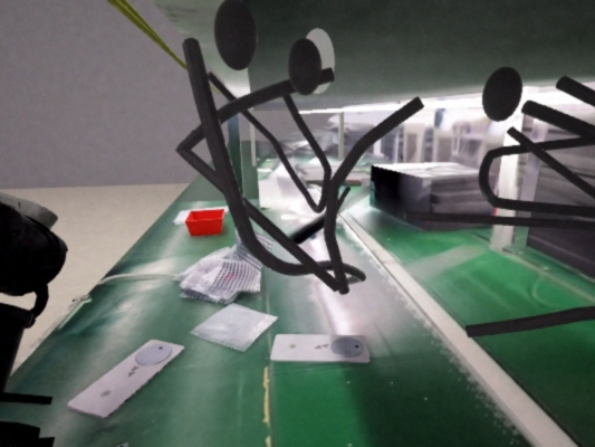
Please estimate how far the spot at pixel column 498, row 0 lies from the white rectangular panel at column 135, row 372. (Unit: metres)
Answer:
0.621
depth of the white rectangular panel at column 135, row 372 relative to the spot at pixel column 498, row 0, how much more
(Unit: metres)
Answer:
0.359
How much more remote from the camera is the spot at pixel column 581, row 35 than the spot at pixel column 297, row 114 (metres)?
Answer:
0.066
What depth would a depth sensor at the camera report for the spot at pixel column 442, row 31 (metres)?
Answer:
0.287
